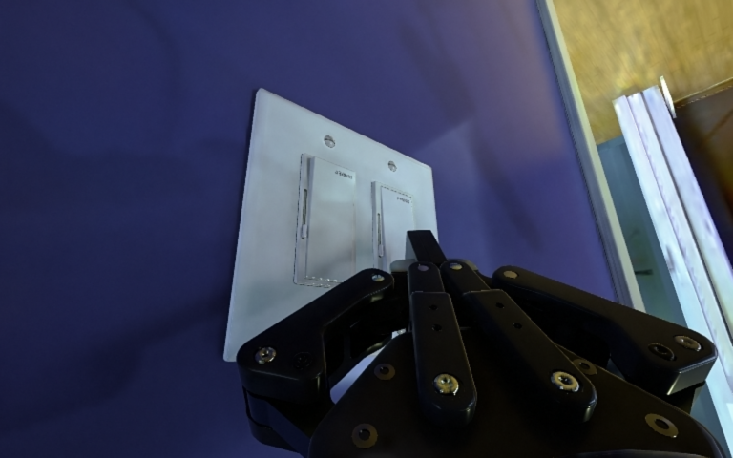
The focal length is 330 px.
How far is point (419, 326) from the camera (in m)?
0.087
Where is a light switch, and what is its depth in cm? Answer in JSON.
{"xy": [328, 253], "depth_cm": 15.7}
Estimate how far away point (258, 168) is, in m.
0.149
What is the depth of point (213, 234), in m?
0.134
